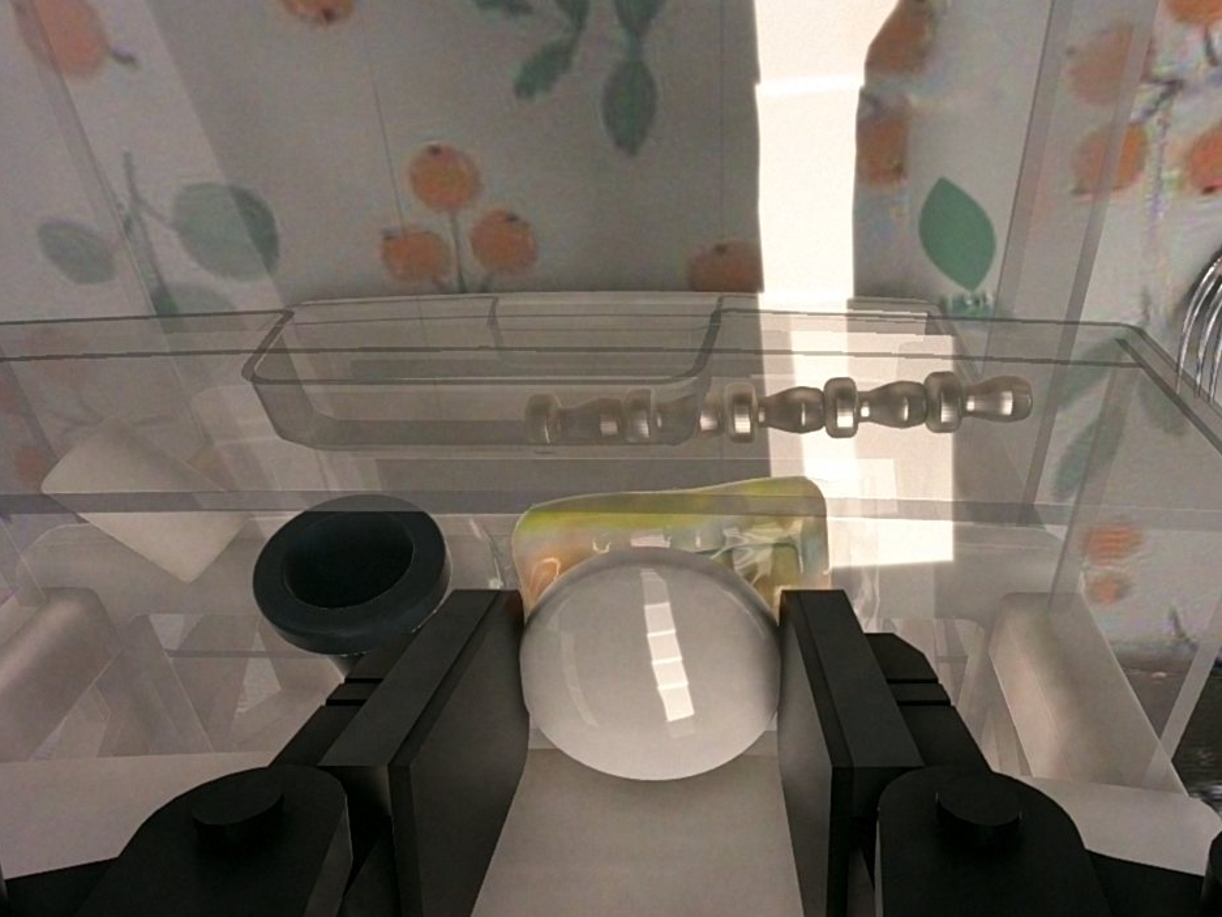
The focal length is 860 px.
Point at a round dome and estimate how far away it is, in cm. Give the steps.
Location: (654, 624)
Edges: (520, 663), (780, 663)
Span in pixels = 780 - 520 = 260 px
Physical span ≈ 2.9 cm
Distance = focal length × physical span / span in pixels = 860 × 2.9 / 260 = 9.6 cm
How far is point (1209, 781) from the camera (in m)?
0.37
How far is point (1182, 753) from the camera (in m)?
0.36
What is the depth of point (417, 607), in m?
0.14
